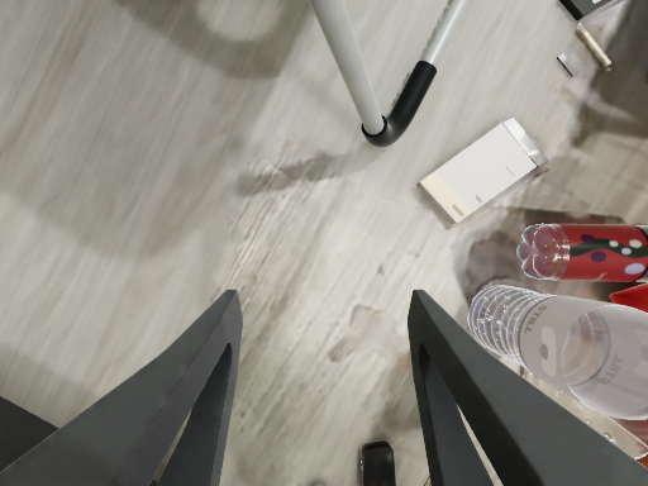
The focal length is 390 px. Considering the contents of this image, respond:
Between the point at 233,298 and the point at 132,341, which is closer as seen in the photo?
the point at 233,298

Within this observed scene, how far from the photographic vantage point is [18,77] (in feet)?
1.230

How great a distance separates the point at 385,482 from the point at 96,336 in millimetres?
302

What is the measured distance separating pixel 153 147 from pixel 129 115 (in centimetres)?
3.9

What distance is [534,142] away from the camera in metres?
0.371

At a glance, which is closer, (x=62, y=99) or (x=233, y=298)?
(x=233, y=298)

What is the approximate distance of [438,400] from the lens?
9.7 centimetres

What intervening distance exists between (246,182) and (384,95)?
0.518 ft

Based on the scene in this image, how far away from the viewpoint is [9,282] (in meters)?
0.369

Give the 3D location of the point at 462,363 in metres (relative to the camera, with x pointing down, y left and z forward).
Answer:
(0.023, -0.027, 0.074)

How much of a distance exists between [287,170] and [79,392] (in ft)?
0.953

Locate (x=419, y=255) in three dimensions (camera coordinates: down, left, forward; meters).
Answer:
(0.012, -0.091, 0.369)

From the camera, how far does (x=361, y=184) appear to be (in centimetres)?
37.1

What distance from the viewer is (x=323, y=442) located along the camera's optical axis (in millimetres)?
364

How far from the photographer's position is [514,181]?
354 millimetres

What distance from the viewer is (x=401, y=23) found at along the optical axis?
1.231 ft
